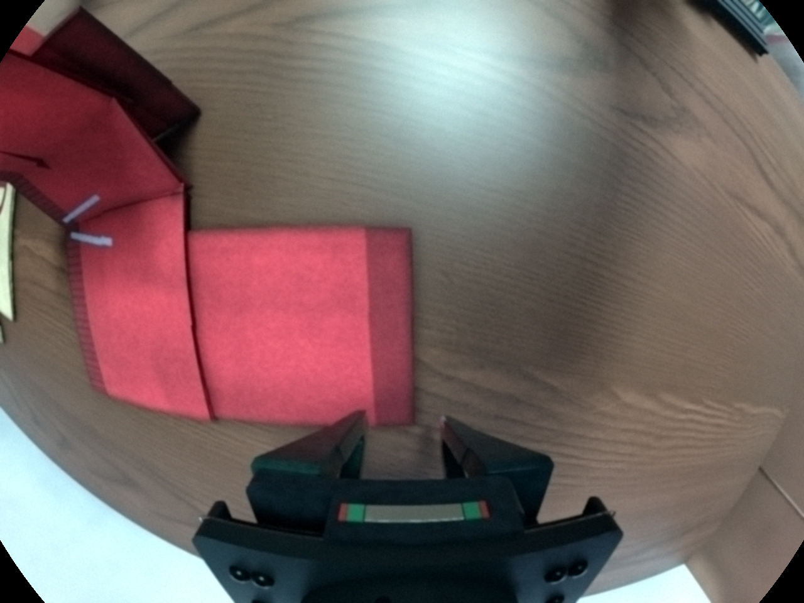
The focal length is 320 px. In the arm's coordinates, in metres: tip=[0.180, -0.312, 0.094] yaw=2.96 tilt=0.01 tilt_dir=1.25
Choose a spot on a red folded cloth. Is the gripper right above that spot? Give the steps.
Red folded cloth: pixel (121, 199)
Going straight down, the gripper lands at: (402, 394)
Error right in the picture ≈ -0.185 m
Error up in the picture ≈ 0.129 m
Picture right, in the arm's axes = (cos(yaw), sin(yaw)) = (cos(2.96), sin(2.96)) = (-0.984, 0.181)
Picture up, in the arm's axes = (-sin(yaw), cos(yaw)) = (-0.181, -0.984)
Move = error right × picture right + error up × picture up = -0.185 × (-0.984, 0.181) + 0.129 × (-0.181, -0.984) = (0.159, -0.160) m
Target = tip + move = (0.180, -0.312) + (0.159, -0.160) = (0.339, -0.472) m
Length of the move = √(0.159² + (-0.160)²) = 0.226 m
Lined up (within 0.02 m)? 0.226 ≥ 0.02, so no
